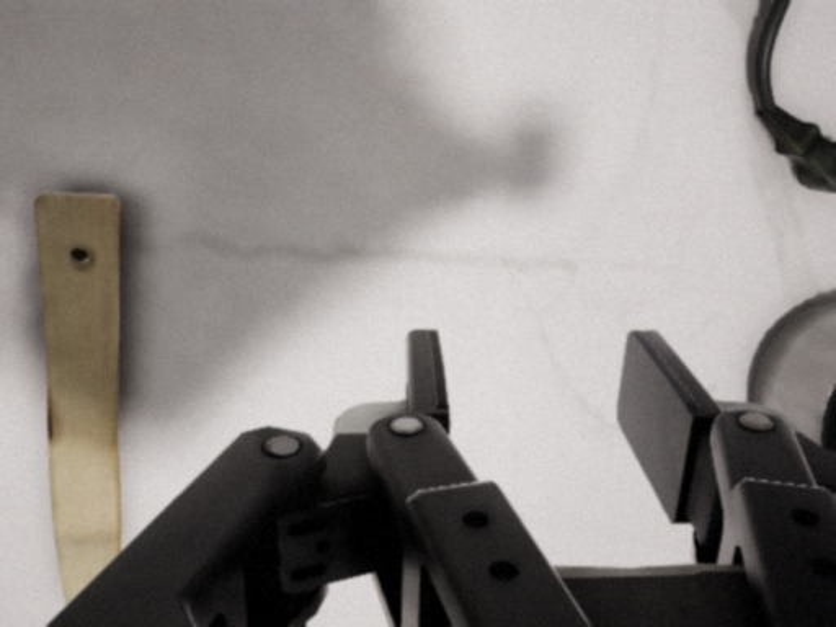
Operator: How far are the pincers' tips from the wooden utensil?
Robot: 159 mm
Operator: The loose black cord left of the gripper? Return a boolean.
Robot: false
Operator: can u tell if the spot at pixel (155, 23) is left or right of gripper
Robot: left
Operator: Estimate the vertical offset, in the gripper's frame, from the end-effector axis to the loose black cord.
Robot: 8 mm up
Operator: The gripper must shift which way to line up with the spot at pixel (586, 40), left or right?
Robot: right
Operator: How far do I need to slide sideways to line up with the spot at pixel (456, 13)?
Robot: 5 mm to the left
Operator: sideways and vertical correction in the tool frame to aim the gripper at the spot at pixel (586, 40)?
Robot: 45 mm to the right, 53 mm up
